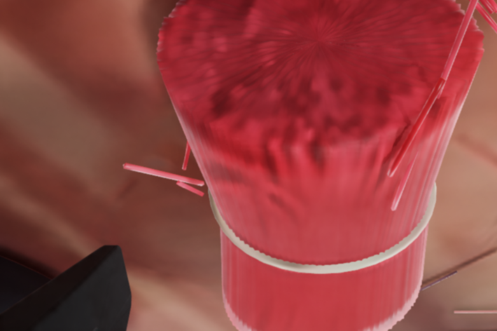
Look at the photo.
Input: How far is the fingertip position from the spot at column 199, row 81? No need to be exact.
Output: 4 cm
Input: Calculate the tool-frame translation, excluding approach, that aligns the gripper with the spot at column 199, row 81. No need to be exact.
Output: 2 cm to the left, 4 cm up
